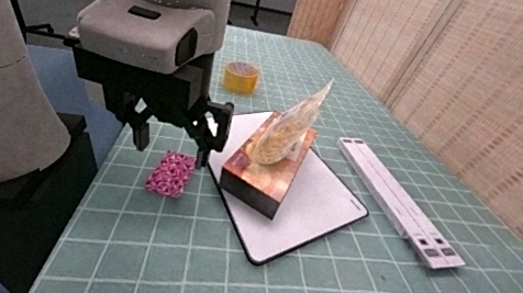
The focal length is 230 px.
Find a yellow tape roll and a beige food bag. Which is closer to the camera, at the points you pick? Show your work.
Yellow tape roll: at (247, 76), depth ≈ 59.7 cm
Beige food bag: at (278, 142), depth ≈ 32.7 cm
Compare the depths: 32.7 < 59.7
Answer: beige food bag
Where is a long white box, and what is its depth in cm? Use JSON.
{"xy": [363, 162], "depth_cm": 46.3}
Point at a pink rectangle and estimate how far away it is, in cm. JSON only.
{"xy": [178, 166], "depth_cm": 38.4}
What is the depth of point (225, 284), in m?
0.263
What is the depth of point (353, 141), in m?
0.519
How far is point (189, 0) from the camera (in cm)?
17.0
